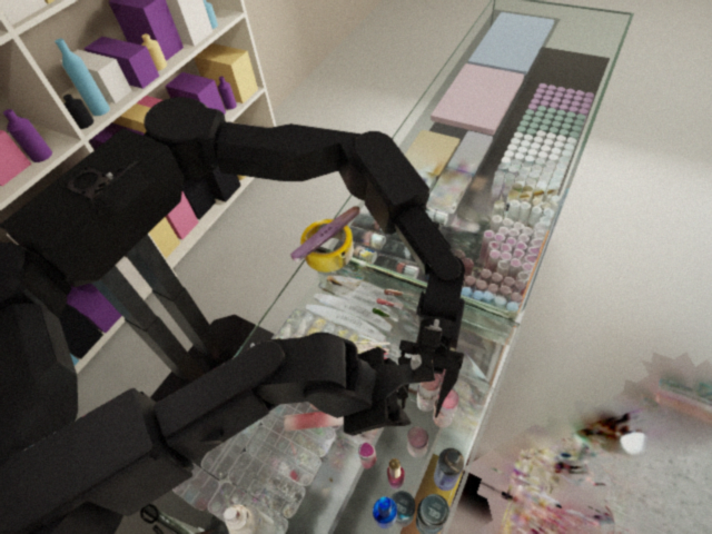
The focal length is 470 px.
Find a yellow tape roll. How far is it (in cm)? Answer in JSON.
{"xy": [339, 257], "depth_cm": 94.4}
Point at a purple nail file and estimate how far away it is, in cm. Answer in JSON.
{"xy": [329, 229], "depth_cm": 96.0}
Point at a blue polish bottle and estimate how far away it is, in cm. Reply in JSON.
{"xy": [385, 523], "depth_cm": 65.1}
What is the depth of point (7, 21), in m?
1.37
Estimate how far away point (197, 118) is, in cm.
86.4
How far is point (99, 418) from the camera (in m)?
0.49
